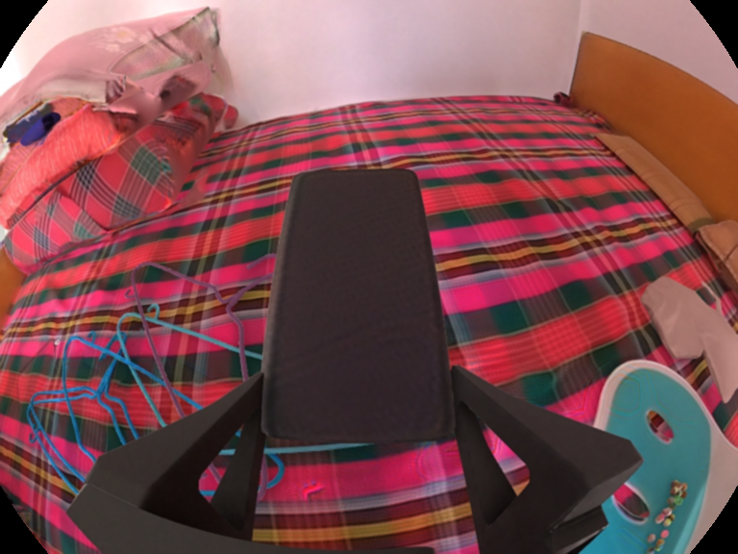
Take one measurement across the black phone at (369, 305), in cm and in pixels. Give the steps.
Real span ≈ 7.4 cm
Endpoints: (268, 305), (441, 305)
Span in pixels = 441 − 268 = 173 px
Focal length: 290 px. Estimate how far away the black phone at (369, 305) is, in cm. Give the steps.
Depth = focal length × real span / span in pixels = 290 × 7.4 / 173 = 12.4 cm
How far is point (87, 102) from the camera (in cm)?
28.3
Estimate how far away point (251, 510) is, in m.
0.07
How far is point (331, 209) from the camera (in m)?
0.15
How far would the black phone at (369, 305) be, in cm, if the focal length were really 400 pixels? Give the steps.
Depth = focal length × real span / span in pixels = 400 × 7.4 / 173 = 17.1 cm
